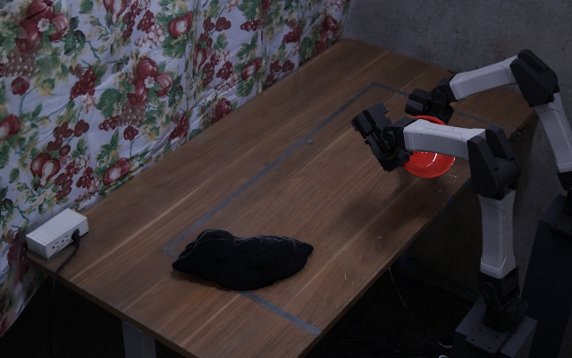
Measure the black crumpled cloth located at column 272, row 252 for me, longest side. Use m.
0.3 meters.
